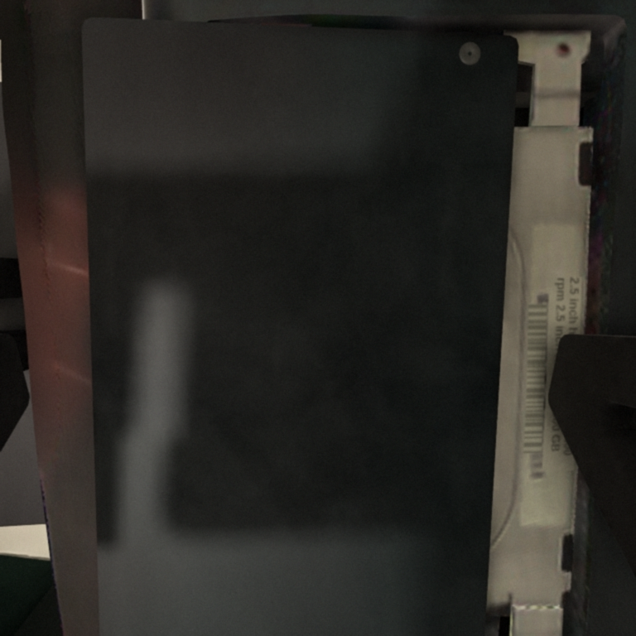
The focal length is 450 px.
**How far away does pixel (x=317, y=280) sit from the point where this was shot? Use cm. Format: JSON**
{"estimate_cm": 8.5}

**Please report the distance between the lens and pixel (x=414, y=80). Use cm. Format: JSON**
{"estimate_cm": 8.2}

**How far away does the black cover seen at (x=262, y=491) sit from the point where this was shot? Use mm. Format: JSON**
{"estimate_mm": 88}

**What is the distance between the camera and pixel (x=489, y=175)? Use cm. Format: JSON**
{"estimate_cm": 8.4}

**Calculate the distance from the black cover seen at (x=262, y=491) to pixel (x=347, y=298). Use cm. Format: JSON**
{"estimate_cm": 4.1}

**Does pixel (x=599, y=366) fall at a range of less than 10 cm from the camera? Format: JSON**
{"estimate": true}

